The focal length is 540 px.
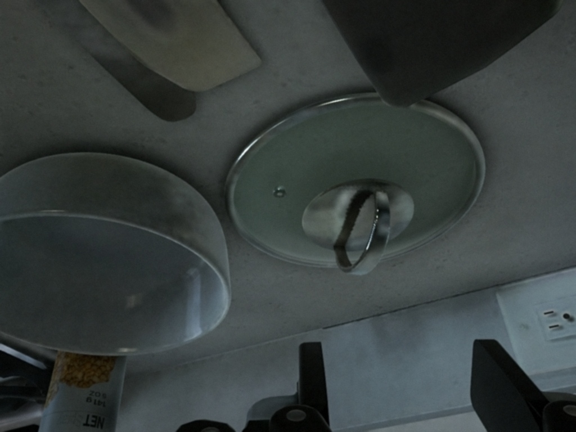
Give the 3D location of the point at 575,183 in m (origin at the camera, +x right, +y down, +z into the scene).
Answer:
(0.206, -0.023, 0.385)

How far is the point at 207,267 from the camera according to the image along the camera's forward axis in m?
0.41

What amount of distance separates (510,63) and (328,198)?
0.427 ft

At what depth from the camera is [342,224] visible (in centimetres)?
35.9

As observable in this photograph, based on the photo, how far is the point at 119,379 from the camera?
43.7 cm

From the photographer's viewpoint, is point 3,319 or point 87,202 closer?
point 87,202

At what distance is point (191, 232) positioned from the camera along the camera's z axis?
317 millimetres

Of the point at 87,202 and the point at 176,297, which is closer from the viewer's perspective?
the point at 87,202

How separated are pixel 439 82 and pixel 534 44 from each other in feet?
0.33

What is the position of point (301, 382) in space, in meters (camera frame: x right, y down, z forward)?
(0.003, 0.042, 0.137)

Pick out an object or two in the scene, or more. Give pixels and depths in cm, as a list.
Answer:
- glass pot lid [388,166]: 33.2 cm
- grey bowl [70,229]: 39.4 cm

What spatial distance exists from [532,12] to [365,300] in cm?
33.3

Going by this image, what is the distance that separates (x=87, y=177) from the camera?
0.995 feet

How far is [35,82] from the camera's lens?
29.7 centimetres

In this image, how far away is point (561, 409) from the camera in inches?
4.59

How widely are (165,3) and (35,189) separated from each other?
0.410 feet

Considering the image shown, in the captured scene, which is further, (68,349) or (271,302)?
(271,302)

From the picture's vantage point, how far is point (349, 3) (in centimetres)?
22.8
